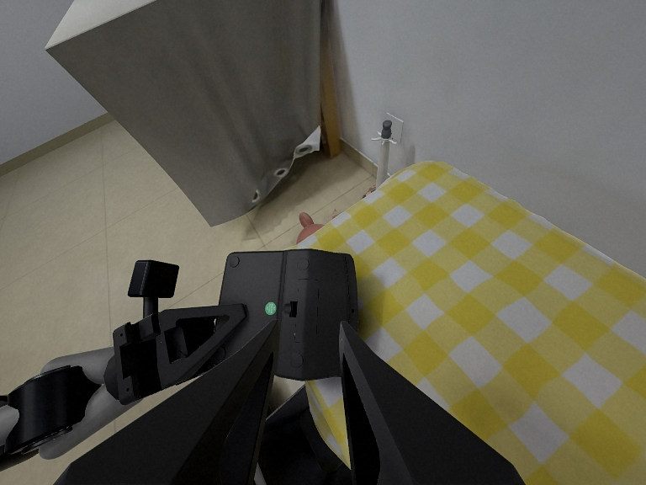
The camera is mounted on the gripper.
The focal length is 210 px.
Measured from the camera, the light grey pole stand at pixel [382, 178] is 89.7 centimeters away.
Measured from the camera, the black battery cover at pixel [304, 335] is 18.8 centimeters away.
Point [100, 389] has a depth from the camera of 21.3 centimeters.
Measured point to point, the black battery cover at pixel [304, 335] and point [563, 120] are 63.3 centimeters apart.
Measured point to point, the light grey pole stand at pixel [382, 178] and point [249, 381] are 92.8 centimeters apart.
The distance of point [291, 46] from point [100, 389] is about 103.6 centimeters.
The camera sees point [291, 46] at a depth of 78.2 centimeters.
